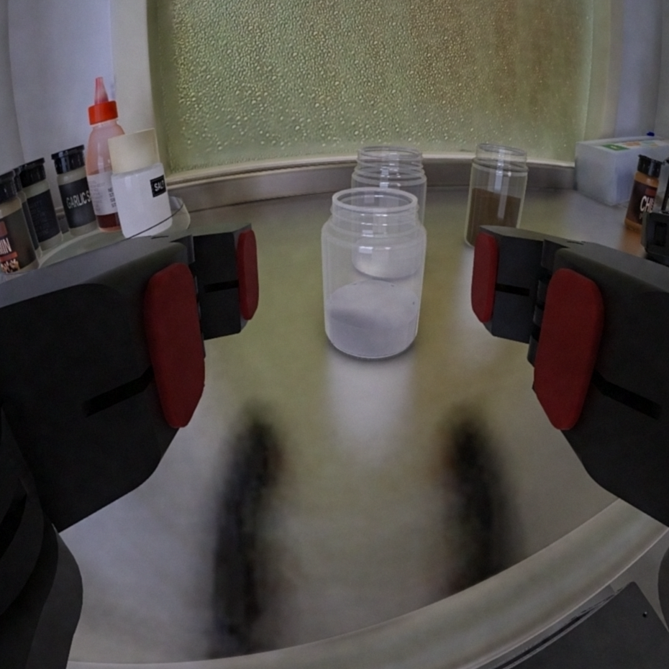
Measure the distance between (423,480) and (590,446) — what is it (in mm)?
85

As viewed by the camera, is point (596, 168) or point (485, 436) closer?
point (485, 436)

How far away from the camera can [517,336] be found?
12.7cm

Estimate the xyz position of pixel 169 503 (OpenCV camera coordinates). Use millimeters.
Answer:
(-65, 66, 129)

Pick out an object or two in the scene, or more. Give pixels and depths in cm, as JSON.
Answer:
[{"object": "clear jar", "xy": [382, 219], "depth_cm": 15.9}, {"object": "beige cap", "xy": [143, 148], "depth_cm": 28.2}, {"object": "black lid spice jar", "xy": [11, 250], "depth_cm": 24.9}]

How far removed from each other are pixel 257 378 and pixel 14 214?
0.28 meters

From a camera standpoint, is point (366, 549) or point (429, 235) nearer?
point (366, 549)

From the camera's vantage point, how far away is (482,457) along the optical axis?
0.473 feet

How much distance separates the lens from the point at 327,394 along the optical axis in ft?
0.59

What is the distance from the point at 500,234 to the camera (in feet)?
0.40

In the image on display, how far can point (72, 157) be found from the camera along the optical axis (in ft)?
1.00

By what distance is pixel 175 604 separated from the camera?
9.6 centimetres

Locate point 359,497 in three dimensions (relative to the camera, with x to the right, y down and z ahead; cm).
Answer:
(0.9, 6.1, 13.3)

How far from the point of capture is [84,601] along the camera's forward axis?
0.296ft

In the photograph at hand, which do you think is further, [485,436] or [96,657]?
[485,436]

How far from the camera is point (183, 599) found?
3.85 inches

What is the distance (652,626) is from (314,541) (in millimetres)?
592

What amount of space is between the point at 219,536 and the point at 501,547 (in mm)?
101
